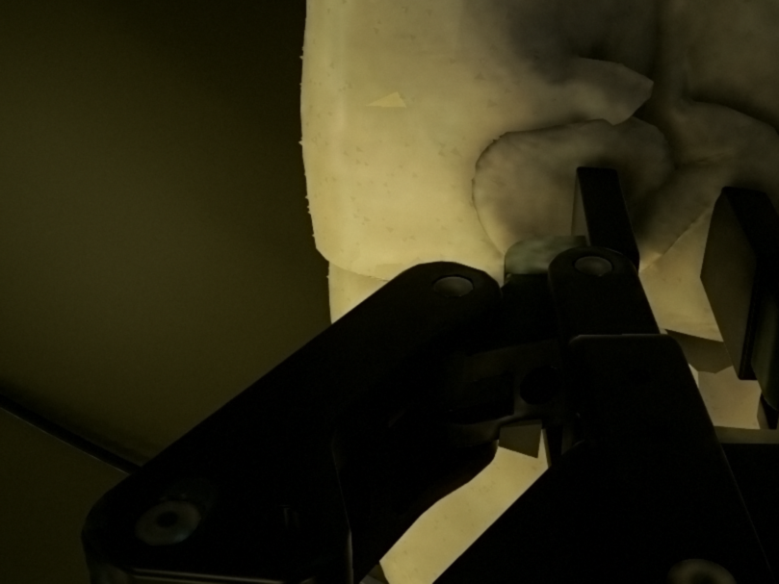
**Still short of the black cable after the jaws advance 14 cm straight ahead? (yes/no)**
Yes.

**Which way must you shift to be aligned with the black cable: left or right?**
The lateral correction needed for the black cable is to the left.

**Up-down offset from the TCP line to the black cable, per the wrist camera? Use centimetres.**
In end-effector coordinates, the vertical delta from the gripper's pointing axis to the black cable is 23.4 cm down.

